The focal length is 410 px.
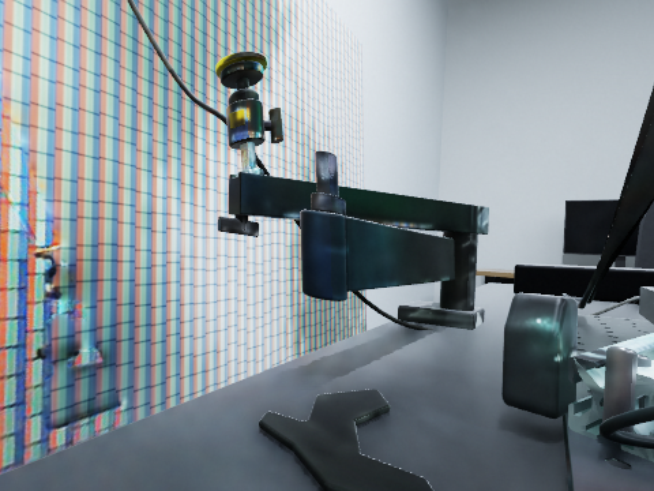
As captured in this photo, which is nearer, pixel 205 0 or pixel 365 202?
pixel 365 202

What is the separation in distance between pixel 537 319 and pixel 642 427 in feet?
0.148

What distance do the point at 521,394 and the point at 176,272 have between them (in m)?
0.839

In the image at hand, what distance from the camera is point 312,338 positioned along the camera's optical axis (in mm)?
1452

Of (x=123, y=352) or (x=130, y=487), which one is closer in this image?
(x=130, y=487)

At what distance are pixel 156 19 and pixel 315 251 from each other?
890 millimetres

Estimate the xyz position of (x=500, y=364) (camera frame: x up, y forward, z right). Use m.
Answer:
(-0.078, 0.277, 0.112)

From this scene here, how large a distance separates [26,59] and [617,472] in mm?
840

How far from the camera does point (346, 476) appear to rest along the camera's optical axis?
4.79 inches

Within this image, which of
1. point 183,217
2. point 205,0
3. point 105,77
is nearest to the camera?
point 105,77

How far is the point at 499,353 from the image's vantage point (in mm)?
308

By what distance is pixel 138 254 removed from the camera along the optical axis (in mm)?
808

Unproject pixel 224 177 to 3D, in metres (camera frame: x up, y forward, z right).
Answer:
(0.175, 1.052, -0.269)

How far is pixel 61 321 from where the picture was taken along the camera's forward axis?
66.7cm

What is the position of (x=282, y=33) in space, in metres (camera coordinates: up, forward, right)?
(0.689, 1.333, -0.147)

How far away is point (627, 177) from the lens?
0.323 meters

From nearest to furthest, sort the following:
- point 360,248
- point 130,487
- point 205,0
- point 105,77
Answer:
point 130,487, point 360,248, point 105,77, point 205,0

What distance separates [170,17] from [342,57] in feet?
3.261

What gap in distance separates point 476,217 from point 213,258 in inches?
28.79

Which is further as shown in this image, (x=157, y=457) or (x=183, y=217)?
(x=183, y=217)

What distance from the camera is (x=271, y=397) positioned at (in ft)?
0.629

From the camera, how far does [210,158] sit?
1008 mm

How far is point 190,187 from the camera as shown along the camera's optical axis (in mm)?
943
